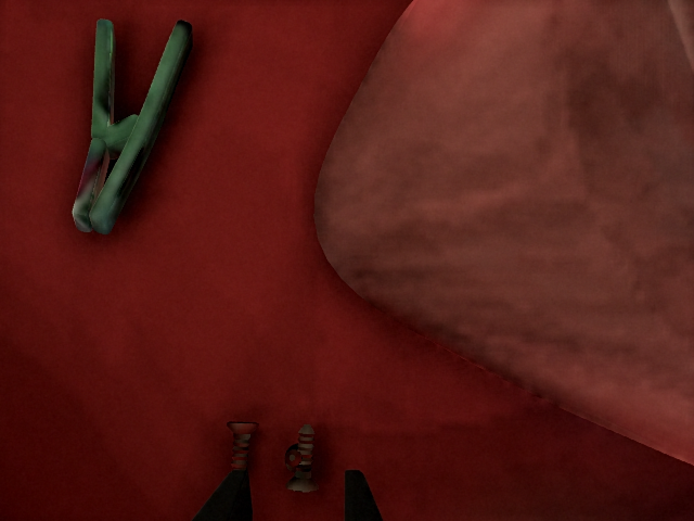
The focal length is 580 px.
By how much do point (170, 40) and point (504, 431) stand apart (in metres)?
0.14

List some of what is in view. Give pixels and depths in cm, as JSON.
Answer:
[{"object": "green clothes peg", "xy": [99, 208], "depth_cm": 14.4}, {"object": "loose screw", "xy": [242, 440], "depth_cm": 14.1}]

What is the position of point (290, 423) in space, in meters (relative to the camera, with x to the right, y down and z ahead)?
(-0.014, 0.042, 0.147)

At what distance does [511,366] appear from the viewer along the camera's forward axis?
0.313ft

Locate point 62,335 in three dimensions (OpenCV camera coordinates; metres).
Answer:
(-0.073, 0.019, 0.147)

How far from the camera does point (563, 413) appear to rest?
0.15 m

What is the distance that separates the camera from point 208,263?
0.16 metres

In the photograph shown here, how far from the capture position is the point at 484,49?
6.3 centimetres

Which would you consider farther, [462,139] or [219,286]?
[219,286]

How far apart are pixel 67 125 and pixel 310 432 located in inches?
4.27

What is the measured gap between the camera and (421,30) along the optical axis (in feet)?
0.35

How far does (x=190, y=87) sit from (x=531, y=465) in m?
0.14

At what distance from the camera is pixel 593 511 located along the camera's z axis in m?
0.14

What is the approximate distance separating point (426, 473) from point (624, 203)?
11.6 cm

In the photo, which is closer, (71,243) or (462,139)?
(462,139)

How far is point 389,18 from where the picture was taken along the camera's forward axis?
0.563ft

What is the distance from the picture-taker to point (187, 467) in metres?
0.14

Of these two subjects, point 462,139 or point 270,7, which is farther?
point 270,7
